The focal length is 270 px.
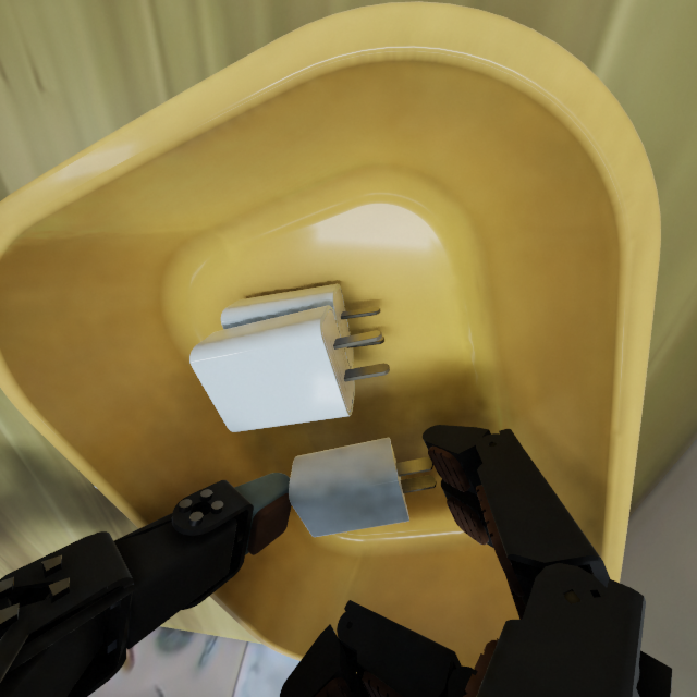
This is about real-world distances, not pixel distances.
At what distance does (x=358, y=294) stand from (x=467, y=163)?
0.199 feet

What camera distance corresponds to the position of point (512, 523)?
0.221 ft

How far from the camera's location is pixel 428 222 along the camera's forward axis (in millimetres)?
103

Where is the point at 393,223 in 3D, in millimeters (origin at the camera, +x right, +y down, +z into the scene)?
(17, -48, 105)

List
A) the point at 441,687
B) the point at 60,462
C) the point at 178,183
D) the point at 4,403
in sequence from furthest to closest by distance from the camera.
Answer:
the point at 60,462 → the point at 4,403 → the point at 441,687 → the point at 178,183

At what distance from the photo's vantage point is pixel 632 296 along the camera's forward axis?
50 mm

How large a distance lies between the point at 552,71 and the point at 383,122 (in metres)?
0.032

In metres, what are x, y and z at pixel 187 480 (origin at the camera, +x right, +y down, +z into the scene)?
(-0.072, 0.060, 0.123)

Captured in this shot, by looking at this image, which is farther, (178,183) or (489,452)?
(489,452)

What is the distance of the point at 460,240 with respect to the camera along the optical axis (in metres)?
0.103

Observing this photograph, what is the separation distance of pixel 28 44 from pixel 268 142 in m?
0.119

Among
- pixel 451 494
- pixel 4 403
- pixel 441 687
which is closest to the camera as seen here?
pixel 441 687

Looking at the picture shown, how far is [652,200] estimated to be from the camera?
44mm

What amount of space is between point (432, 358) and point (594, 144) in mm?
94

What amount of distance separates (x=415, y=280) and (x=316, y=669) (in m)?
0.153

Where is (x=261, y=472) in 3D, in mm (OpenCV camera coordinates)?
(-53, 75, 167)

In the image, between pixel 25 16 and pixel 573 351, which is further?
pixel 25 16

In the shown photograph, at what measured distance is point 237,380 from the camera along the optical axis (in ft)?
0.292

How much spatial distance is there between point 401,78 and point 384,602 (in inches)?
9.32

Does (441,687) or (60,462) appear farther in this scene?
(60,462)

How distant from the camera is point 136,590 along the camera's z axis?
7.2 cm

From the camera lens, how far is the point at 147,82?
9.6cm

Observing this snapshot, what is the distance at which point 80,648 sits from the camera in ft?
0.218
